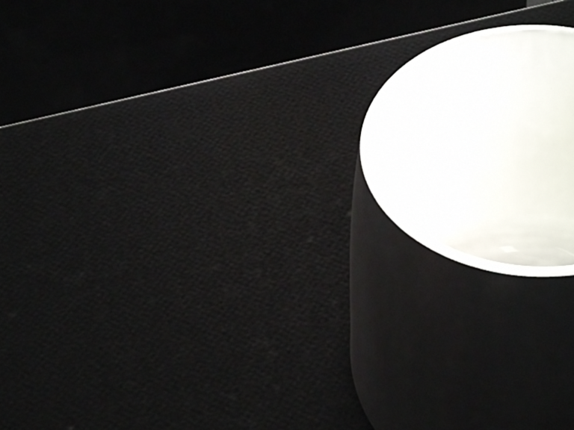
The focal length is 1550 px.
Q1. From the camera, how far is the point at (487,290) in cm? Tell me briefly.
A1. Relative to the camera, the point at (487,290) sits at a depth of 33.7 centimeters.

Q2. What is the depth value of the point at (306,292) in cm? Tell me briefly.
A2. Looking through the camera, the point at (306,292) is about 45.0 centimeters away.

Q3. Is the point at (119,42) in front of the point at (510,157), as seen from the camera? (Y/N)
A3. N

